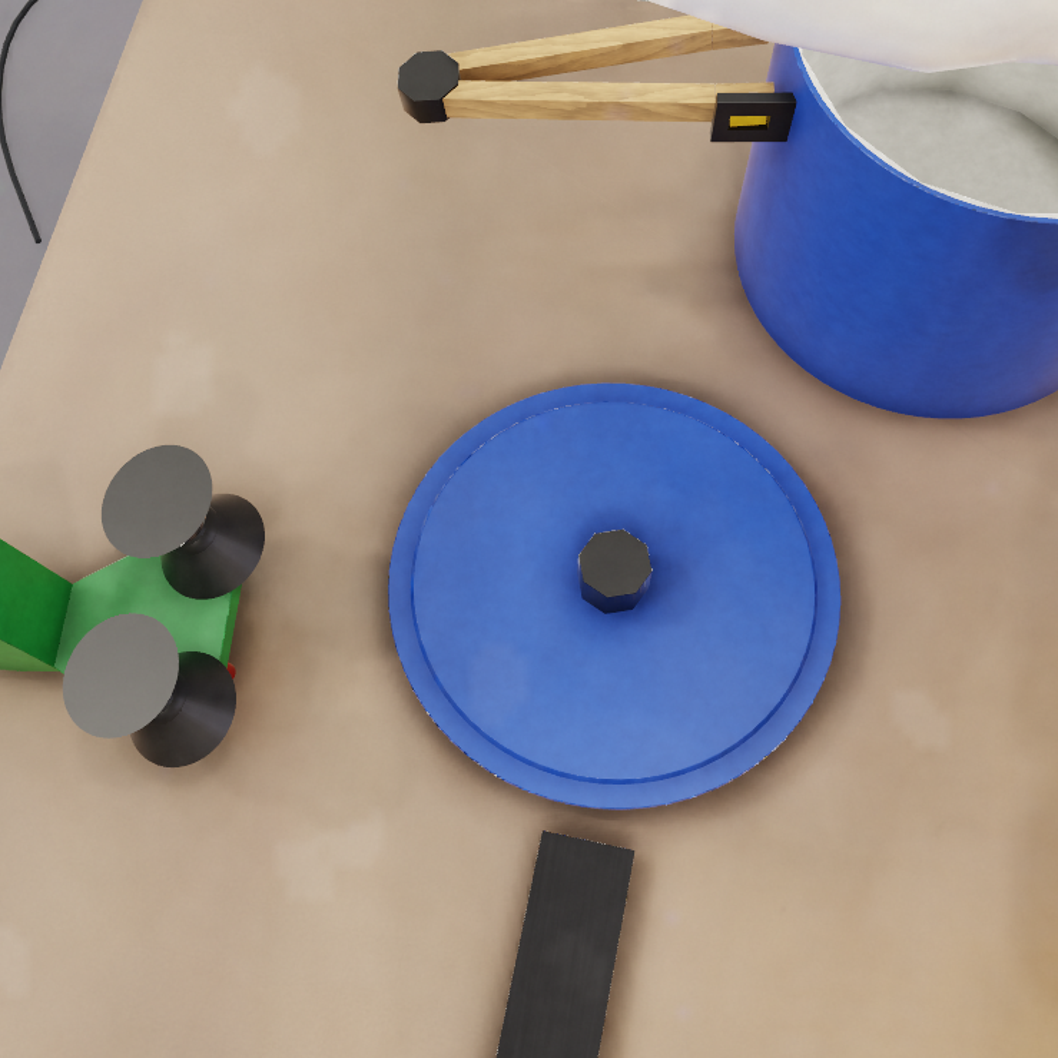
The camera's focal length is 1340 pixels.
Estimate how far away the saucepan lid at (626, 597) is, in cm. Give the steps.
Actual size ≈ 16.1 cm
Opposite edges: (388, 597), (840, 597)
Size in pixels = 840 - 388 = 452 px
Distance from the camera = focal length * actual size / size in pixels = 1340 * 16.1 / 452 = 47.7 cm
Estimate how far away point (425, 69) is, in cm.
45.8
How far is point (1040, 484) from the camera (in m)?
0.50
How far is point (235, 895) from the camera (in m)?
0.46
